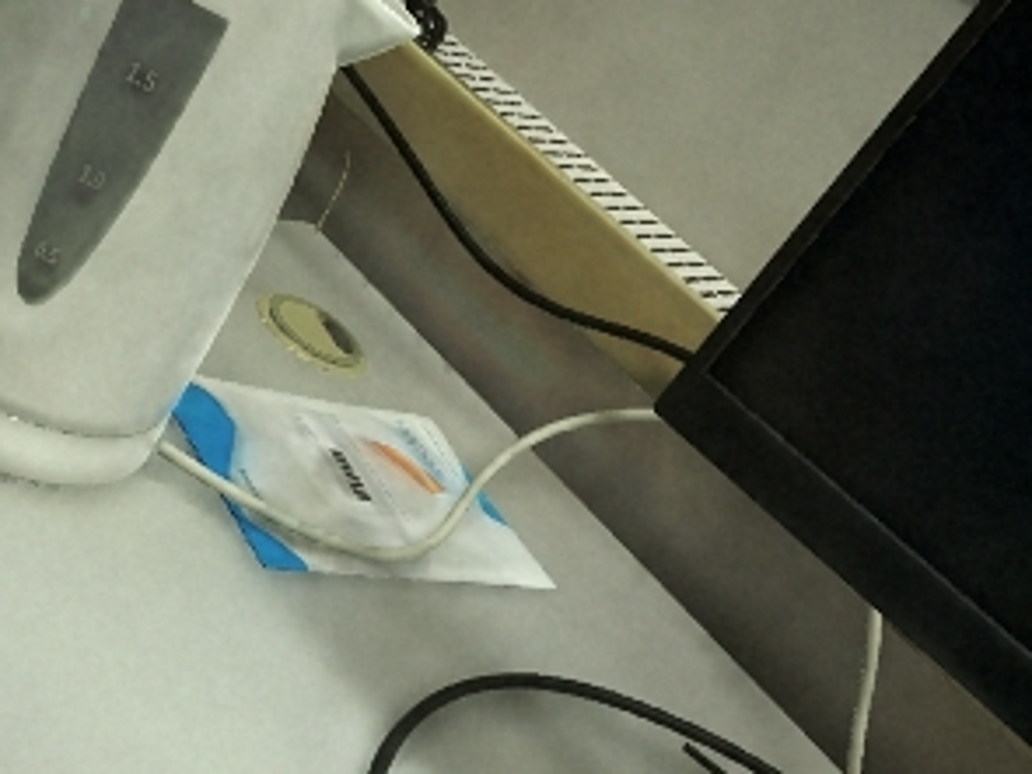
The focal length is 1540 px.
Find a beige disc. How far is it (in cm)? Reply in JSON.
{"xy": [285, 309], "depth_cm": 86.8}
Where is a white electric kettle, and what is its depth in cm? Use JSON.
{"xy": [204, 8], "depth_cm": 51.4}
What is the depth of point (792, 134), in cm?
84.1
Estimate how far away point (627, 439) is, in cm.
91.8
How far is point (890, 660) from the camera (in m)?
0.835
